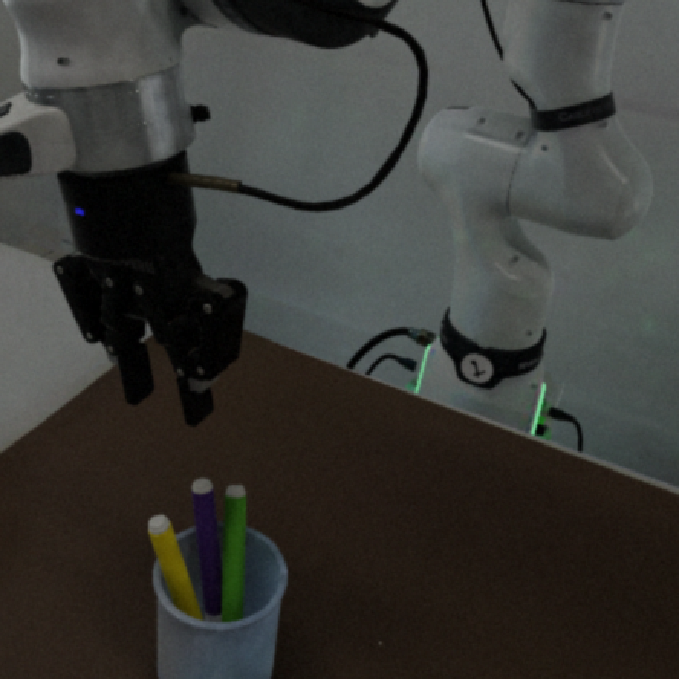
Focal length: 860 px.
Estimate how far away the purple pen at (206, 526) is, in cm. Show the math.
Actual span ≈ 10.3 cm
Endpoints: (201, 478), (216, 616)
Span in pixels = √((216 − 201)² + (616 − 478)²) = 139 px
Depth = focal length × actual span / span in pixels = 860 × 10.3 / 139 = 63.7 cm
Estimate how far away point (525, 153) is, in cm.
87.7
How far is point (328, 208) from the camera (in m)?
0.457
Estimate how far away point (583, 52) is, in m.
0.818
